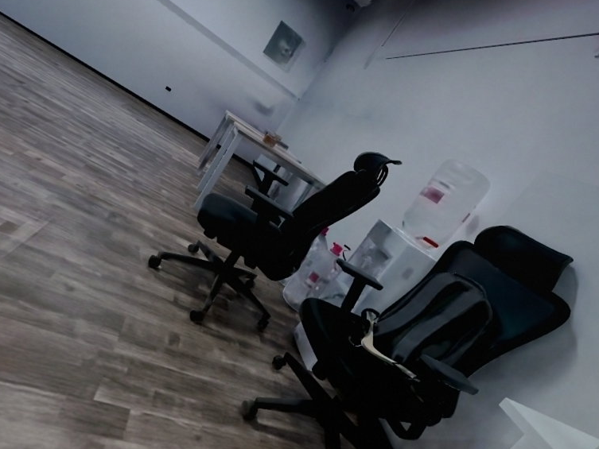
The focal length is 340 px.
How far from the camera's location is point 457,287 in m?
1.324

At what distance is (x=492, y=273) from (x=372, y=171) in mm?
700

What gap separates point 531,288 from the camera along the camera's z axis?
1.248 meters

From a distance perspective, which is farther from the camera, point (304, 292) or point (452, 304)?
point (304, 292)

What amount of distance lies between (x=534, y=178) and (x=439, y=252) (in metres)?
0.542

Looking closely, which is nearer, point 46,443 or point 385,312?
point 46,443

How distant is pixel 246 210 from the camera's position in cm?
190.7

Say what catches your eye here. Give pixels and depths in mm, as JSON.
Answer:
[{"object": "chair", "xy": [293, 237], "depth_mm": 1797}, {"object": "black backpack", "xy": [442, 316], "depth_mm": 1263}, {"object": "light wooden clothes hanger", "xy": [367, 341], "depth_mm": 1289}]

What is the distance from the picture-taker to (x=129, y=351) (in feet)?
3.862

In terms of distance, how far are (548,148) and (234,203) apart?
1.573 metres

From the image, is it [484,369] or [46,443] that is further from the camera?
[484,369]

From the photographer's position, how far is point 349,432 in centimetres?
132.6

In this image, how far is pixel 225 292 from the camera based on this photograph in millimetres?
1910

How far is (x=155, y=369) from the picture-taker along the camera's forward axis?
1179 mm

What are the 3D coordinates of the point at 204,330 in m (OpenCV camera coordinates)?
(-0.428, 0.481, 1.518)

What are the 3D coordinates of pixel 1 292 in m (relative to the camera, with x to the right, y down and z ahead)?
(-0.954, 0.219, 1.071)

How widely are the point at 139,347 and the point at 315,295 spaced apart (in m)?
1.212

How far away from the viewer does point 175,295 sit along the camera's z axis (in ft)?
5.284
